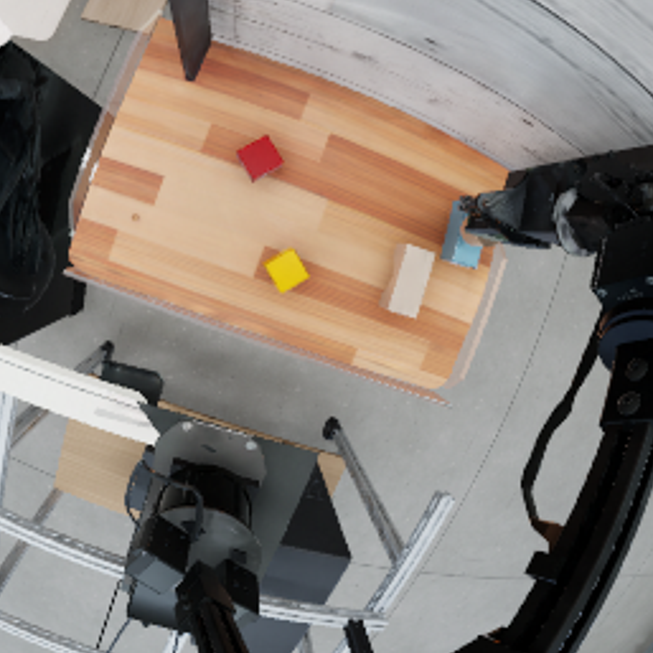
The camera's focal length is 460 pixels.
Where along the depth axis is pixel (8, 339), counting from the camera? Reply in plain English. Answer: 540 millimetres or so.
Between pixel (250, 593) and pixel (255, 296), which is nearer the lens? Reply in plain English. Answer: Pixel (250, 593), by the look of it.
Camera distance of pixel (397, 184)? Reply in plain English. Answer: The camera is 416 millimetres from pixel (397, 184).
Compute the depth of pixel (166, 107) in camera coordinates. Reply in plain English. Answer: About 361 millimetres.
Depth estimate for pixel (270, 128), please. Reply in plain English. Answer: Looks like 384 millimetres.
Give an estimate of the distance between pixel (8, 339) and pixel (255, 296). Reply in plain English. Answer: Looks like 411 millimetres.
